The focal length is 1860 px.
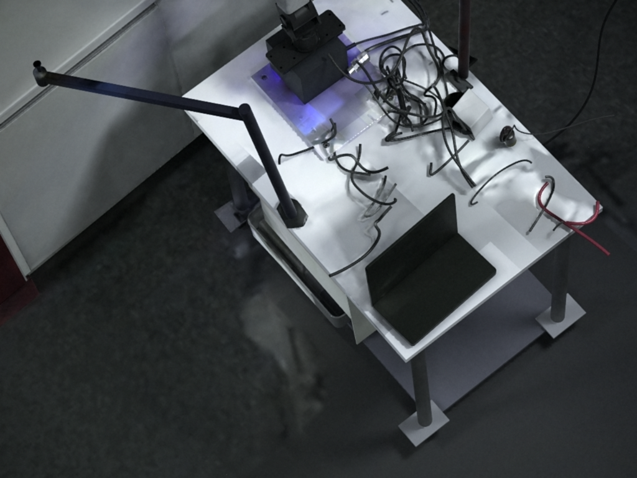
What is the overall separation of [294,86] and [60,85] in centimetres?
72.8

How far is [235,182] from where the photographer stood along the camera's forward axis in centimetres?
506.4

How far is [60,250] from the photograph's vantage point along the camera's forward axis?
208.67 inches

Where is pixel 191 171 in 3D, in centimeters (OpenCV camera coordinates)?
(-36.8, -19.5, 537.4)

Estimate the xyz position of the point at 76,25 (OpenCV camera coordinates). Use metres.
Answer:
(-0.592, -0.524, 4.551)

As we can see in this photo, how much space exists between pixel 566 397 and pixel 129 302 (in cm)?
124.2

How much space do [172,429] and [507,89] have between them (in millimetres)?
1390

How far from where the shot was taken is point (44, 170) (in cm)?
480.0

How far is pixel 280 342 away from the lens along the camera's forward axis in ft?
16.853

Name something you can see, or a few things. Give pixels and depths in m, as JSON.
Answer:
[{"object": "laptop", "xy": [432, 264], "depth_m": 4.361}, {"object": "small white box", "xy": [480, 113], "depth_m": 4.488}]

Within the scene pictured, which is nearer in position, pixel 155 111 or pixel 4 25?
pixel 4 25

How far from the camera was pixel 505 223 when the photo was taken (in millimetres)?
4408

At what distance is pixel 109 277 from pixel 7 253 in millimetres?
391

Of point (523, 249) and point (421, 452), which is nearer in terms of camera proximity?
point (523, 249)

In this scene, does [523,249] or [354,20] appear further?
[354,20]

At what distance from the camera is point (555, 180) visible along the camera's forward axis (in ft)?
14.569

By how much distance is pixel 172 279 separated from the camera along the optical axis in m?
5.238

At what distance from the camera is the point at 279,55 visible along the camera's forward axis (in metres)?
4.463
